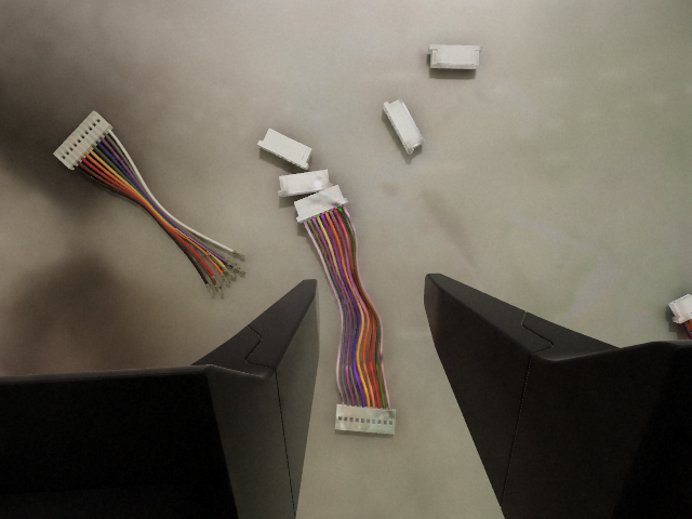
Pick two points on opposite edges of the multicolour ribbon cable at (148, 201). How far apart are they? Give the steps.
Real span ≈ 8.9 cm
Endpoints: (73, 131), (222, 271)
Apparent span = sqrt((222 - 73)^2 + (271 - 131)^2) = 204 px
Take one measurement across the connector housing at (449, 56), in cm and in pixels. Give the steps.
Real span ≈ 2.1 cm
Endpoints: (430, 56), (478, 57)
Apparent span = sqrt((478 - 430)^2 + (57 - 56)^2) = 48 px
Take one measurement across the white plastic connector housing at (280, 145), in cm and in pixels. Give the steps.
Real span ≈ 2.1 cm
Endpoints: (264, 138), (309, 159)
Apparent span = sqrt((309 - 264)^2 + (159 - 138)^2) = 50 px
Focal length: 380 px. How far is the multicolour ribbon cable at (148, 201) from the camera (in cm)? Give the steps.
Distance = focal length * real span / apparent span = 380 * 8.9 / 204 = 16.6 cm
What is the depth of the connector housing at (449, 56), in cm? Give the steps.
Distance = focal length * real span / apparent span = 380 * 2.1 / 48 = 16.6 cm
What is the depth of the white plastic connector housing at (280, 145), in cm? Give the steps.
Distance = focal length * real span / apparent span = 380 * 2.1 / 50 = 16.0 cm
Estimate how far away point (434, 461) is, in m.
0.170
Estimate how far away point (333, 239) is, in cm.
16.6
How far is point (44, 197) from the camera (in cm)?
17.1
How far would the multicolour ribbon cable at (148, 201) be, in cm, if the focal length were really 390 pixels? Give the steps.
Distance = focal length * real span / apparent span = 390 * 8.9 / 204 = 17.0 cm
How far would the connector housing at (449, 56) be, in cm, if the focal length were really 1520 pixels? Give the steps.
Distance = focal length * real span / apparent span = 1520 * 2.1 / 48 = 66.5 cm
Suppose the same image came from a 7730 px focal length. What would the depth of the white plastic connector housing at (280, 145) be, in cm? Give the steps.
Distance = focal length * real span / apparent span = 7730 * 2.1 / 50 = 324.7 cm
